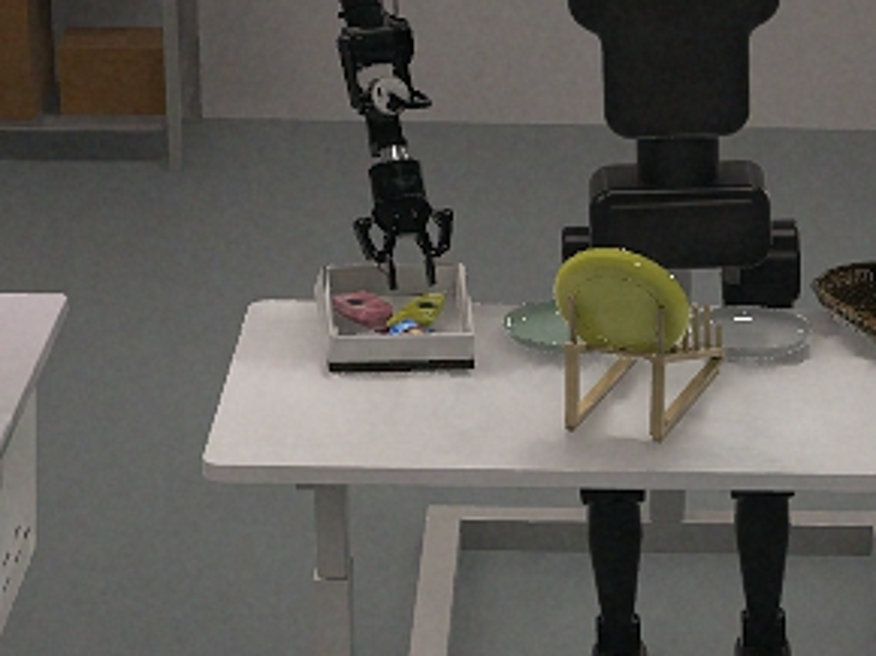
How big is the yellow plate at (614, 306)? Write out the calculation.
Real span ≈ 17.4 cm
Opposite edges: (556, 289), (688, 308)
Span in pixels = √((688 − 556)² + (308 − 289)²) = 133 px
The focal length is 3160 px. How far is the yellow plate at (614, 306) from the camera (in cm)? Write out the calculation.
Distance = focal length × real span / span in pixels = 3160 × 17.4 / 133 = 413.4 cm
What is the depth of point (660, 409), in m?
4.057
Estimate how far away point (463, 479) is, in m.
3.991
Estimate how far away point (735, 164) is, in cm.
472.2
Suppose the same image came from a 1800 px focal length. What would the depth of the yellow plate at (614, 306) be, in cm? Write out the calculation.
Distance = focal length × real span / span in pixels = 1800 × 17.4 / 133 = 235.5 cm
